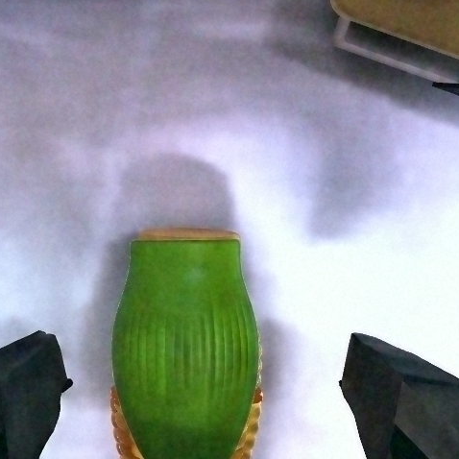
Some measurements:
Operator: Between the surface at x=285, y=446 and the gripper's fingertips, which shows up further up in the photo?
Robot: the gripper's fingertips
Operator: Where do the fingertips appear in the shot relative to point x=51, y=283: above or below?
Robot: below
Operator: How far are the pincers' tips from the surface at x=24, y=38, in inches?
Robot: 4in
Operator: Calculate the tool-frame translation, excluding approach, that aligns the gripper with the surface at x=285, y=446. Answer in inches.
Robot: right: 1in, down: 2in
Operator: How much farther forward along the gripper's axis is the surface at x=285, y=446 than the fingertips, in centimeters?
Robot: 4cm
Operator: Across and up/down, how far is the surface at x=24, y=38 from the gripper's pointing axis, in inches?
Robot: left: 2in, up: 3in
